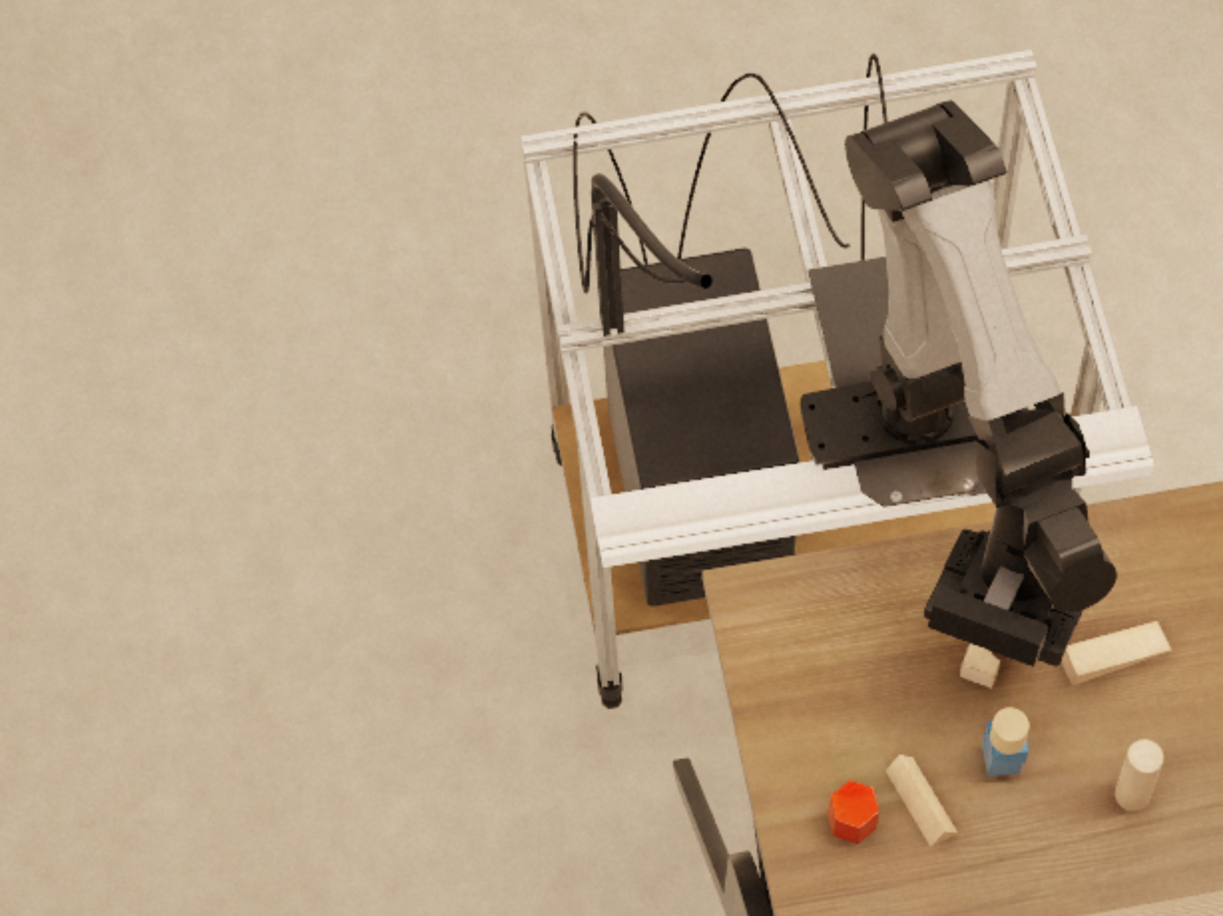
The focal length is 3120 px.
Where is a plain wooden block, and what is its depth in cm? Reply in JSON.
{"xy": [1110, 656], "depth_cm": 267.2}
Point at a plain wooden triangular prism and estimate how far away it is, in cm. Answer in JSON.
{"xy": [901, 769], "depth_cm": 262.9}
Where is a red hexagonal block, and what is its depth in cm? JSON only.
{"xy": [843, 805], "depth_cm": 259.2}
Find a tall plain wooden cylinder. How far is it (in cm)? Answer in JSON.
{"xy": [1132, 791], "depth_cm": 258.0}
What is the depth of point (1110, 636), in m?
2.683
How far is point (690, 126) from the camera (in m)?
2.995
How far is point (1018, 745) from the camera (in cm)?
257.4
